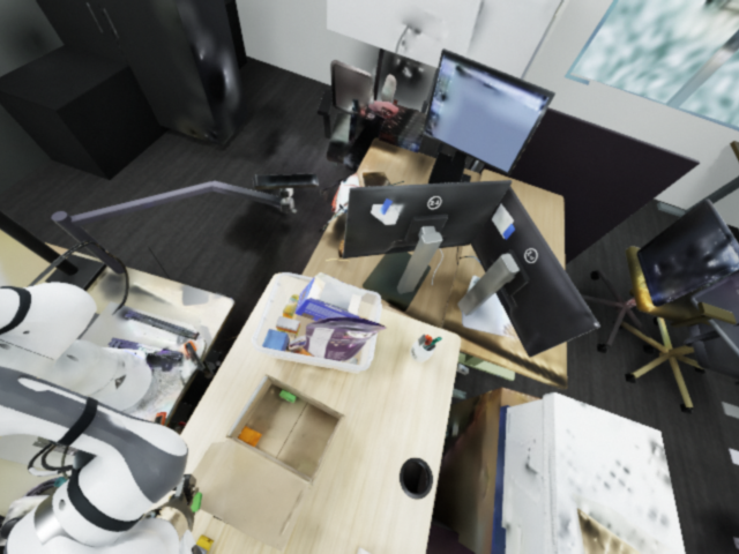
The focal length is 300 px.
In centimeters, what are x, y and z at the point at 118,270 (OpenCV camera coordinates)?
(-81.0, -2.1, 102.9)

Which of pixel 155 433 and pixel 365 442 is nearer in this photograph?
pixel 155 433

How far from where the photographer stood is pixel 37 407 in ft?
1.104

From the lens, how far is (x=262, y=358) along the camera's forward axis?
0.925 meters

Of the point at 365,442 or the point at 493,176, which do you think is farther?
the point at 493,176

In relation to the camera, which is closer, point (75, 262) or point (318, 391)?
point (318, 391)

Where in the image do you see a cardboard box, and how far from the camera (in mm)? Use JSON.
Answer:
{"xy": [248, 503], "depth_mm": 678}

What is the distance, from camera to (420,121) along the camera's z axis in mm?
1761

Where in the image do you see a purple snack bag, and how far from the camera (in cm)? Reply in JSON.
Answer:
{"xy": [355, 330], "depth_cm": 76.2}

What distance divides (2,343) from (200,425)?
0.435 m

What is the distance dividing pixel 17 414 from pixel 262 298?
27.35 inches

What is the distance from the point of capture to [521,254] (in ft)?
3.138

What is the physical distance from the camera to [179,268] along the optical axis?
6.430 ft

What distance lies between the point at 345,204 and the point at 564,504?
1.272 meters

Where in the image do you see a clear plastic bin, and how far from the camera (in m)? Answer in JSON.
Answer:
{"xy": [283, 282], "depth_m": 0.933}

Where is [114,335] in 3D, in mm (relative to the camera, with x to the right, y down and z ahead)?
(-760, 175, 952)

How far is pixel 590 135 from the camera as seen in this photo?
1422 mm

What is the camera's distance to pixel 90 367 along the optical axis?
674mm

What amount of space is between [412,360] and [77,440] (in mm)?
783

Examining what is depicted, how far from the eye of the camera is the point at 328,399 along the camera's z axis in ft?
2.921
